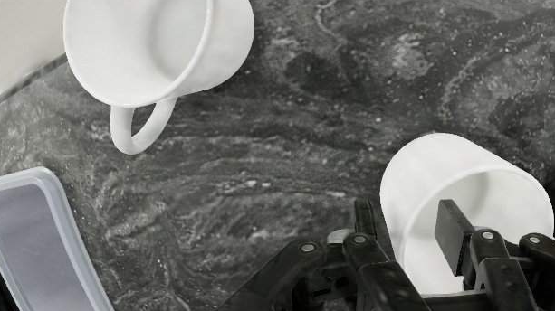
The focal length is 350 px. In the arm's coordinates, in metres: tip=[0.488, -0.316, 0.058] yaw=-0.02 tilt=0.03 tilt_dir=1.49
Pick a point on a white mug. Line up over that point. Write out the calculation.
White mug: at (123, 11)
Going straight down, the gripper lands at: (387, 182)
Offset right in the picture ≈ -0.154 m
Offset up in the picture ≈ 0.109 m
Picture right, in the arm's axes = (cos(yaw), sin(yaw)) = (cos(-0.02), sin(-0.02)) = (1.000, -0.020)
Picture up, in the arm's axes = (-sin(yaw), cos(yaw)) = (0.020, 1.000)
Move = offset right · picture right + offset up · picture up = -0.154 · (1.000, -0.020) + 0.109 · (0.020, 1.000) = (-0.152, 0.112) m
Goal = tip + move = (0.488, -0.316) + (-0.152, 0.112) = (0.336, -0.204) m
Length of the move = √((-0.152)² + 0.112²) = 0.189 m
Lined up before the move (within 0.02 m)? 0.189 ≥ 0.02, so no
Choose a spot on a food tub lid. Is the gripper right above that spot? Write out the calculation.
Food tub lid: at (55, 307)
Going straight down, the gripper lands at: (387, 182)
Offset right in the picture ≈ -0.331 m
Offset up in the picture ≈ -0.157 m
Picture right, in the arm's axes = (cos(yaw), sin(yaw)) = (cos(-0.02), sin(-0.02)) = (1.000, -0.020)
Picture up, in the arm's axes = (-sin(yaw), cos(yaw)) = (0.020, 1.000)
Move = offset right · picture right + offset up · picture up = -0.331 · (1.000, -0.020) + (-0.157) · (0.020, 1.000) = (-0.334, -0.150) m
Goal = tip + move = (0.488, -0.316) + (-0.334, -0.150) = (0.154, -0.466) m
Length of the move = √((-0.334)² + (-0.150)²) = 0.366 m
Lined up (within 0.02 m)? 0.366 ≥ 0.02, so no
